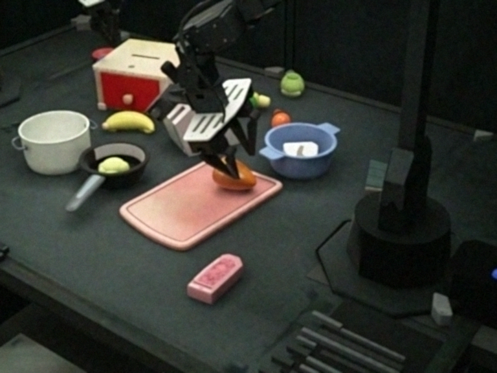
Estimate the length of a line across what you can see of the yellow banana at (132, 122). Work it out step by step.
True size ≈ 8.3 cm
Opposite edges: (106, 121), (152, 123)
Apparent size = √((152 − 106)² + (123 − 121)²) = 46 px
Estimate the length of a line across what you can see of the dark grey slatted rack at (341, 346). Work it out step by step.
True size ≈ 12.5 cm
Opposite edges: (301, 333), (403, 368)
Apparent size = √((403 − 301)² + (368 − 333)²) = 108 px
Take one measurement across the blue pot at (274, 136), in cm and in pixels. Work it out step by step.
True size ≈ 11.4 cm
Opposite edges: (259, 151), (332, 151)
Apparent size = 332 − 259 = 73 px
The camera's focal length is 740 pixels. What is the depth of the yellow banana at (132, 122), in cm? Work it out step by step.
Depth = focal length × true size ÷ apparent size = 740 × 8.3 ÷ 46 = 133.5 cm
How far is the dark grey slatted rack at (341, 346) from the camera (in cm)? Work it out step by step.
Depth = focal length × true size ÷ apparent size = 740 × 12.5 ÷ 108 = 85.6 cm
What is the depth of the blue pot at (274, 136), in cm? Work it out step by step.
Depth = focal length × true size ÷ apparent size = 740 × 11.4 ÷ 73 = 115.6 cm
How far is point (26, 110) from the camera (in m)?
1.40
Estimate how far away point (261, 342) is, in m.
0.87
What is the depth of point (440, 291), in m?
0.93
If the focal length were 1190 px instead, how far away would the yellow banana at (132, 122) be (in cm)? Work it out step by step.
Depth = focal length × true size ÷ apparent size = 1190 × 8.3 ÷ 46 = 214.7 cm
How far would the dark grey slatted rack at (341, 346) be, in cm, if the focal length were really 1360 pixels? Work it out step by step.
Depth = focal length × true size ÷ apparent size = 1360 × 12.5 ÷ 108 = 157.4 cm
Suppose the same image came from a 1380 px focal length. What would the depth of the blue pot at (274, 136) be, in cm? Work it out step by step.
Depth = focal length × true size ÷ apparent size = 1380 × 11.4 ÷ 73 = 215.5 cm
